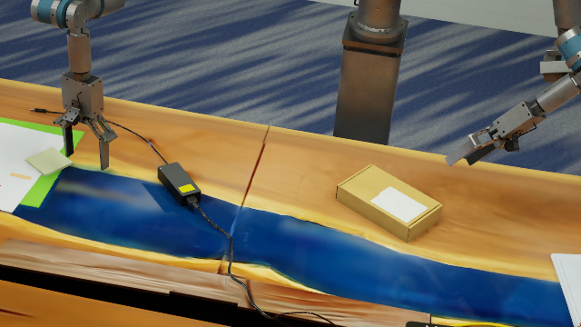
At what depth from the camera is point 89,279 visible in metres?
2.214

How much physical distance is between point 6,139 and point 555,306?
4.246 feet

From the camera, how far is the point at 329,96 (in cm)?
416.5

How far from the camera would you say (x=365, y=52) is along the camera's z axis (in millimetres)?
2695

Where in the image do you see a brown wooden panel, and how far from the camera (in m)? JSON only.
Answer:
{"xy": [75, 264], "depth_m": 2.256}

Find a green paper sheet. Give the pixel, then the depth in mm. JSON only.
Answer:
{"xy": [40, 193], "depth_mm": 2452}

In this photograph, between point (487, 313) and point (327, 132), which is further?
point (327, 132)

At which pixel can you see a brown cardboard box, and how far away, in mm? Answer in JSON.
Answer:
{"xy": [398, 204], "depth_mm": 2446}

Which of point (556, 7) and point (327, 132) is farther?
point (327, 132)

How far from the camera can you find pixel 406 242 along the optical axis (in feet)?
7.902

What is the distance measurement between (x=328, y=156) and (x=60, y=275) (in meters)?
0.736

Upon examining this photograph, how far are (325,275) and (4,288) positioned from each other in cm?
64.7

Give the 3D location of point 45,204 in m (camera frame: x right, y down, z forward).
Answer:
(-0.533, 0.090, 2.427)

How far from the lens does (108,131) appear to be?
241.0 cm

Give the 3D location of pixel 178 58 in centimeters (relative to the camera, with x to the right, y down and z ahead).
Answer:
(-43.3, -40.5, 430.8)

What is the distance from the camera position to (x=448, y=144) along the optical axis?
3.966 m

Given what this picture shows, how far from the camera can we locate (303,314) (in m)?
2.176

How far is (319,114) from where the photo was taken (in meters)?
4.061

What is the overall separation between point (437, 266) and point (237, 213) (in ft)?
1.479

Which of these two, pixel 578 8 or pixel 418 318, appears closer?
pixel 418 318

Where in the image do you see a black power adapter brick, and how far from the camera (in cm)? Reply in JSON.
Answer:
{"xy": [189, 193], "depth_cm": 244.4}
